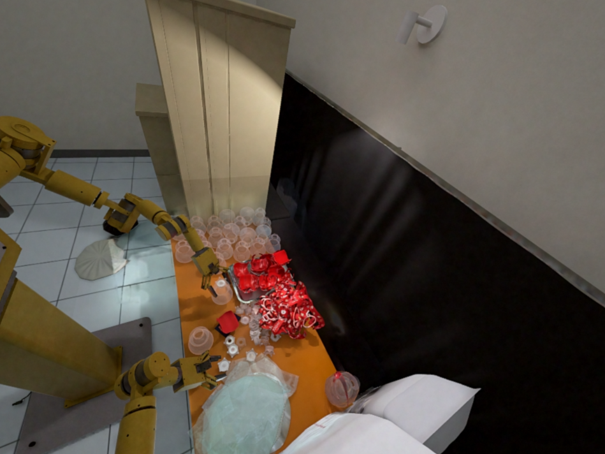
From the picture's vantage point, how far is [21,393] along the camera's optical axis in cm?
85.3

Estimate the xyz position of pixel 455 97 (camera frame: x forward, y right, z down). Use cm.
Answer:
(70.4, 47.8, -40.4)

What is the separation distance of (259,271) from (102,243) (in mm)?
1162

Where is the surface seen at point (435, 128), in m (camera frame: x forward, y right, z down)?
(0.768, 0.456, -0.338)

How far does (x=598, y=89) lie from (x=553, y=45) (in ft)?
0.470

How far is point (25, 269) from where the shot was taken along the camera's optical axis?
1.196 metres

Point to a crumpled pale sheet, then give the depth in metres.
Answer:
(99,253), 1.342 metres

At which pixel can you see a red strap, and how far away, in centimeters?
[303, 310], 100.8 centimeters

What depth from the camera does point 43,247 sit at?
131.5 centimetres

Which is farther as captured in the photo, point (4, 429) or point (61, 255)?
point (61, 255)

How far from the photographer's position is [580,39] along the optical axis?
0.494 metres

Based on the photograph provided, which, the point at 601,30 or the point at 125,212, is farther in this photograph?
the point at 125,212

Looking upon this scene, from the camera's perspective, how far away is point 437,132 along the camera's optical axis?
76.2 cm

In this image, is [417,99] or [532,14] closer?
[532,14]

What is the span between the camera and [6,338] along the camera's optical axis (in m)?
0.478

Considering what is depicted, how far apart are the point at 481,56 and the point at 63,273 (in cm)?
221.3

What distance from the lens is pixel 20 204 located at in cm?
148.9

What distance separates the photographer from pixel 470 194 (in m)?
0.704

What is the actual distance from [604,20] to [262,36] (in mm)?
936
